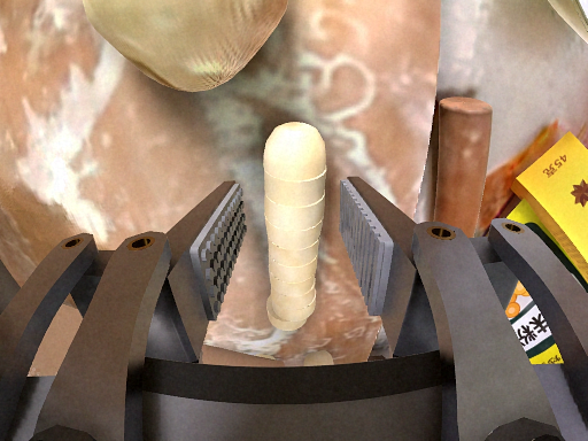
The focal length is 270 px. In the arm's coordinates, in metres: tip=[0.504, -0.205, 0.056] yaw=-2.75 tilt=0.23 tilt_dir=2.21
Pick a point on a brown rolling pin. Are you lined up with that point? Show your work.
Brown rolling pin: at (453, 179)
Going straight down, the gripper lands at: (289, 185)
Offset right in the picture ≈ 0.087 m
Offset up in the picture ≈ 0.000 m
Picture right, in the arm's axes = (cos(yaw), sin(yaw)) = (cos(-2.75), sin(-2.75)) = (-0.924, -0.382)
Picture up, in the arm's axes = (-sin(yaw), cos(yaw)) = (0.382, -0.924)
Move = offset right × picture right + offset up × picture up = 0.087 × (-0.924, -0.382) + 0.000 × (0.382, -0.924) = (-0.080, -0.033) m
Target = tip + move = (0.504, -0.205) + (-0.080, -0.033) = (0.424, -0.238) m
Length of the move = √((-0.080)² + (-0.033)²) = 0.087 m
Lined up (within 0.02 m)? 0.087 ≥ 0.02, so no
